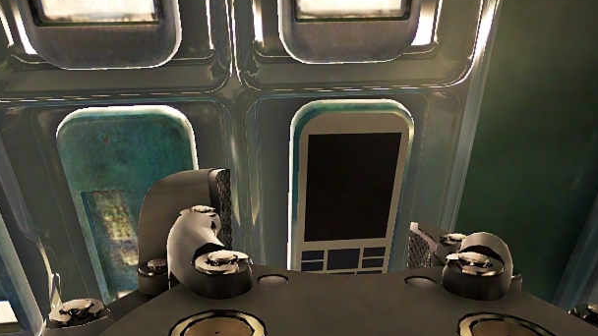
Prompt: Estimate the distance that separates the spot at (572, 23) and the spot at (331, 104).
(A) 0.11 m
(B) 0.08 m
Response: (A)

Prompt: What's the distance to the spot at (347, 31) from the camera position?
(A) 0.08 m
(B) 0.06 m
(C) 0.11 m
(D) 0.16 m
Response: (D)

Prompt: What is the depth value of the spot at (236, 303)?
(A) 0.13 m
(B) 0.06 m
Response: (B)

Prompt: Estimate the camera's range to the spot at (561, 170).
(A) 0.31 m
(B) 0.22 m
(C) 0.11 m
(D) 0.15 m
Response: (B)

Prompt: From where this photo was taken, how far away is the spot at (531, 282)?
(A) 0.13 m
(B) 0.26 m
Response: (B)

